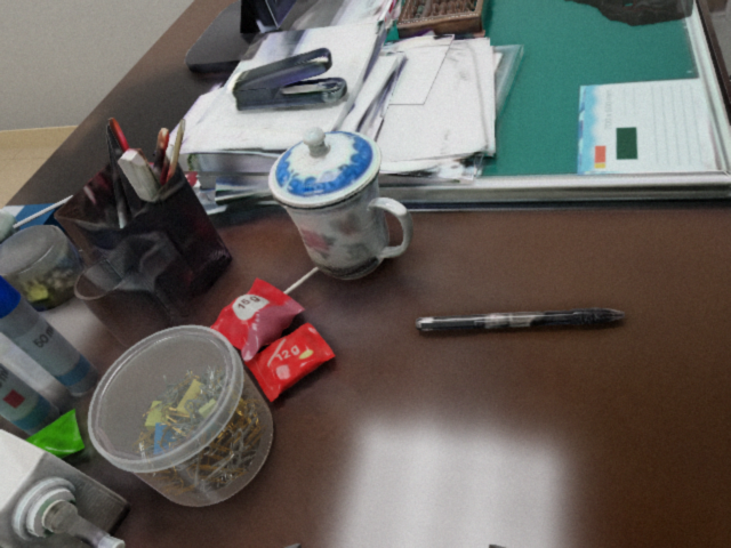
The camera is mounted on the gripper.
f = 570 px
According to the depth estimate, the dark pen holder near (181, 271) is 478 millimetres from the camera.
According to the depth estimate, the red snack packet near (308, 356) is 419 millimetres from the camera.
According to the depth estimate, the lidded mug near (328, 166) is 407 millimetres from the camera.
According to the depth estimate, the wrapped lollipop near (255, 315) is 440 millimetres from the camera.
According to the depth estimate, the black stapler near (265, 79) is 545 millimetres from the camera.
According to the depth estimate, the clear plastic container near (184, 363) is 360 millimetres from the camera.
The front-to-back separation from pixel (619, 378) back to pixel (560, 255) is 80 millimetres.
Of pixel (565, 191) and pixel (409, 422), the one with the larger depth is pixel (565, 191).
